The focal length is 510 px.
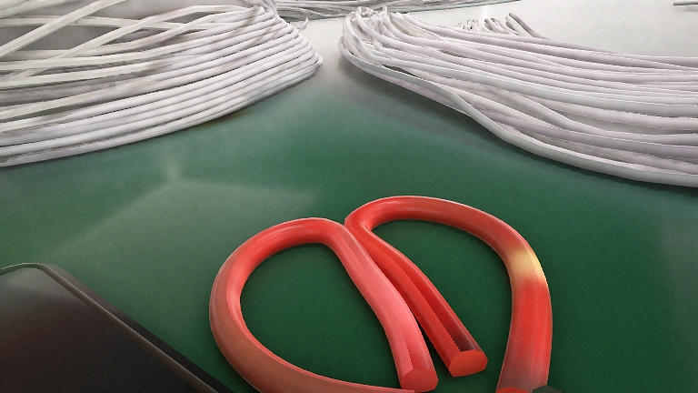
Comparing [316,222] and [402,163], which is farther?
[402,163]

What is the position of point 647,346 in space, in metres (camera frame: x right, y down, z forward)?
(0.060, 0.030, 0.103)

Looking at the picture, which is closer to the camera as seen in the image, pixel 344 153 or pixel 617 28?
pixel 344 153

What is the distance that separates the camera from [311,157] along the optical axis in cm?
21.0

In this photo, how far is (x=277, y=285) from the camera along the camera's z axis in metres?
0.132

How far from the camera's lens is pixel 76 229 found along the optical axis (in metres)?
0.170

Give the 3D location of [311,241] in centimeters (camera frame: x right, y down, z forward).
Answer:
(-1.1, 1.3, 14.8)

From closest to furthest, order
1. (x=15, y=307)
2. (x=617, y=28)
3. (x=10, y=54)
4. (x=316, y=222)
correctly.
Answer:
(x=15, y=307) → (x=316, y=222) → (x=10, y=54) → (x=617, y=28)

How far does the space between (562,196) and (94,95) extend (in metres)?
0.206

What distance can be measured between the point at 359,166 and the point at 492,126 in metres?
0.057

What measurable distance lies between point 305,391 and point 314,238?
0.059m

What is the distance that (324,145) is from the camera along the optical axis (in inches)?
8.72

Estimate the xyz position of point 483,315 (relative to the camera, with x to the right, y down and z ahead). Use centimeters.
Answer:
(3.0, 2.7, 11.5)

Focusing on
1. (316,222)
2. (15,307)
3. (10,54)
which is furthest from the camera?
(10,54)

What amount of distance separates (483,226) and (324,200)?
0.056 m

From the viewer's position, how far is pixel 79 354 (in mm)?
102

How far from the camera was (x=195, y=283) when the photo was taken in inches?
5.36

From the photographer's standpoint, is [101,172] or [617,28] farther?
[617,28]

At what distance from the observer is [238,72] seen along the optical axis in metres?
0.282

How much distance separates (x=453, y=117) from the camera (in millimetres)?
239

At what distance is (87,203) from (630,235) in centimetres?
18.0

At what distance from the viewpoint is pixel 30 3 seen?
0.690ft

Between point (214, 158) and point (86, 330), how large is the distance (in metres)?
0.119
